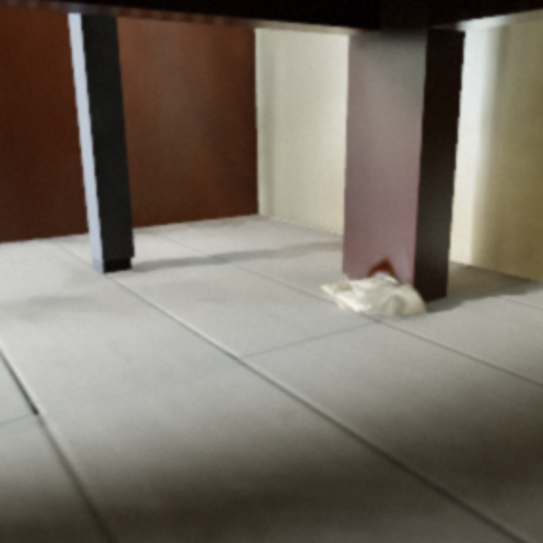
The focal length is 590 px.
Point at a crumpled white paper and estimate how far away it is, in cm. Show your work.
Position in the image: (379, 290)
Edge pixels: (331, 297), (421, 297)
Apparent size = 421 − 331 = 90 px
Actual size ≈ 9.4 cm
Depth = focal length × actual size / apparent size = 590 × 9.4 / 90 = 61.6 cm
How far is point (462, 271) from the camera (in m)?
0.737
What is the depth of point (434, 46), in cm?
54.7
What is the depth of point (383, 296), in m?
0.592
